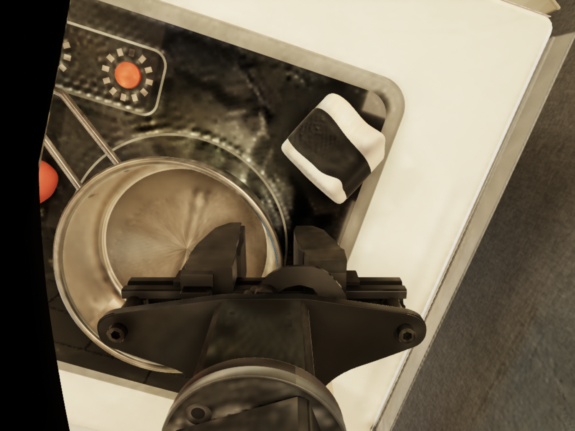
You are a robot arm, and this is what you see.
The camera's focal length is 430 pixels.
<question>Would a move to the left bring the gripper in line with the spot at pixel [537, 21]? Return a boolean.</question>
<answer>False</answer>
<question>How far away along the pointing direction is the spot at pixel [425, 262] from the gripper fingertips? Report lengths in cm. Roughly is fine. Digits only.</question>
<answer>2</answer>
<question>side-to-side offset of the spot at pixel [441, 331] from fingertips
Report lengths in cm. Roughly is fine.</question>
<answer>18 right</answer>
<question>Tell me the distance from the viewpoint to the spot at pixel [537, 21]. Report lengths in cm. Roughly is fine. Digits only.</question>
<answer>18</answer>
<question>How much should the claw move across and up or down to aim at the spot at pixel [425, 262]? Report lengths in cm. Roughly is fine.</question>
<answer>8 right and 1 down</answer>
